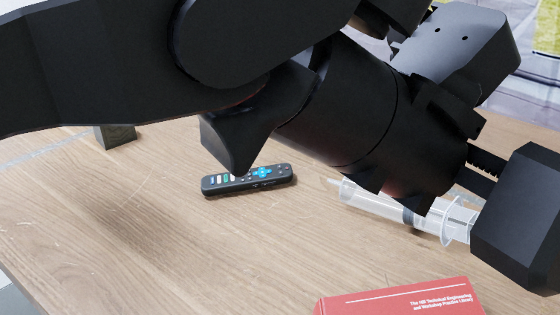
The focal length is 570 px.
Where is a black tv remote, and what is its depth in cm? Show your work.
Pixel: (208, 186)
Endpoints: (200, 187), (292, 172)
Size in the image = √((292 − 200)² + (187 − 172)²) = 93 px
Real size ≈ 13.4 cm
Distance = focal length × real size / size in the image = 570 × 13.4 / 93 = 82.1 cm
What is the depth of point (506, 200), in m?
0.262
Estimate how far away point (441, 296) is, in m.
0.587
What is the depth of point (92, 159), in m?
0.945
